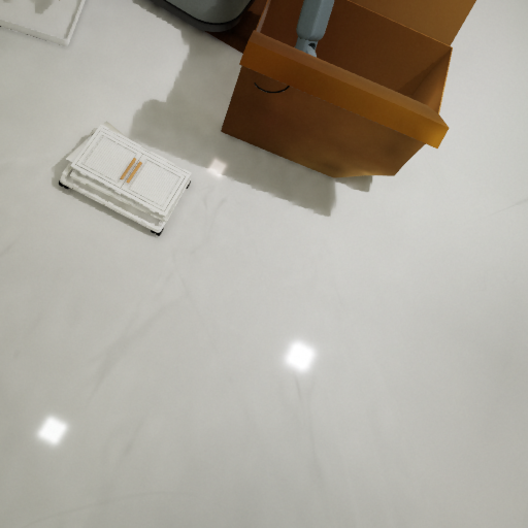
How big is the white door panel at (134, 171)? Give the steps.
Physical span ≈ 36.4 cm
Edge pixels: (84, 145), (178, 195)
Span in pixels = sqrt((178 - 84)^2 + (195 - 145)^2) = 106 px
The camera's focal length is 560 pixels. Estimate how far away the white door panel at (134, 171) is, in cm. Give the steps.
Depth = focal length * physical span / span in pixels = 560 * 36.4 / 106 = 192.3 cm
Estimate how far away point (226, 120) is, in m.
2.162
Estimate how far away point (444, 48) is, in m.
2.087
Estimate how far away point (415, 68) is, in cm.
220.9
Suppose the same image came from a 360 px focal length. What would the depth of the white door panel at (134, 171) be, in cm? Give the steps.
Depth = focal length * physical span / span in pixels = 360 * 36.4 / 106 = 123.6 cm
